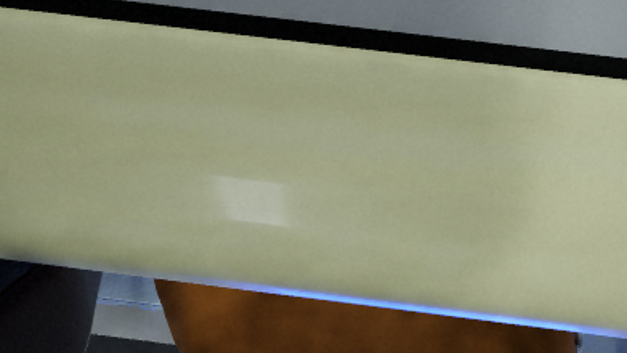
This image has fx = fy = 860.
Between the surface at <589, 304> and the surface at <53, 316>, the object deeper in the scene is the surface at <53, 316>.
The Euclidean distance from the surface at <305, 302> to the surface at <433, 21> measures 2.7 inches.
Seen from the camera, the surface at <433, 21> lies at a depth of 1.3 inches.
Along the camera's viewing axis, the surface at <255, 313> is 4.0 inches out.
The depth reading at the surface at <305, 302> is 3.9 inches.
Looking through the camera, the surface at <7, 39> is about 1.4 inches away.
